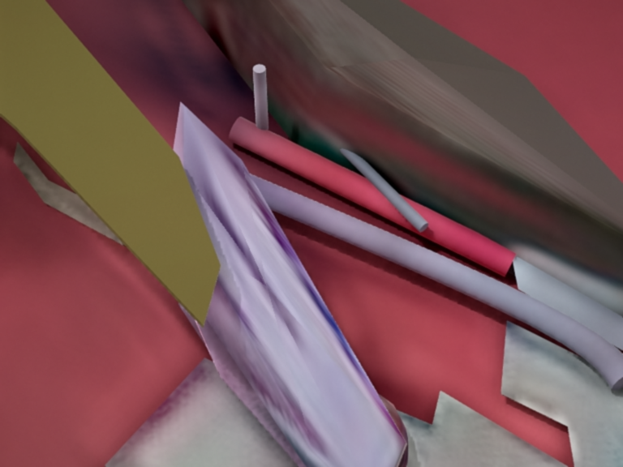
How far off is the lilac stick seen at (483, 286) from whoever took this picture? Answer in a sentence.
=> The lilac stick seen at (483, 286) is at a depth of 22.6 in.
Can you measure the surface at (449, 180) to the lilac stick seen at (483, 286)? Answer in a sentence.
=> The surface at (449, 180) and the lilac stick seen at (483, 286) sit about 2.1 in from each other.
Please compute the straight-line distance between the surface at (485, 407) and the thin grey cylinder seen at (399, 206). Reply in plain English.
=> Straight-line distance, the surface at (485, 407) to the thin grey cylinder seen at (399, 206): 4.1 in.
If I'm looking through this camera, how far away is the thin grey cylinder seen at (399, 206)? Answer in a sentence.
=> The depth of the thin grey cylinder seen at (399, 206) is 23.6 in.
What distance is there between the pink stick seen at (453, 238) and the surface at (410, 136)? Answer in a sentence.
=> Measured in 3D, the distance from the pink stick seen at (453, 238) to the surface at (410, 136) is 2.1 in.
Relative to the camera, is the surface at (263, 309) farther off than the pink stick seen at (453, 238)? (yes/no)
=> No
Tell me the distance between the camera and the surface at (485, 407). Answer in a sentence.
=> Measured from the camera, the surface at (485, 407) is 21.9 in away.
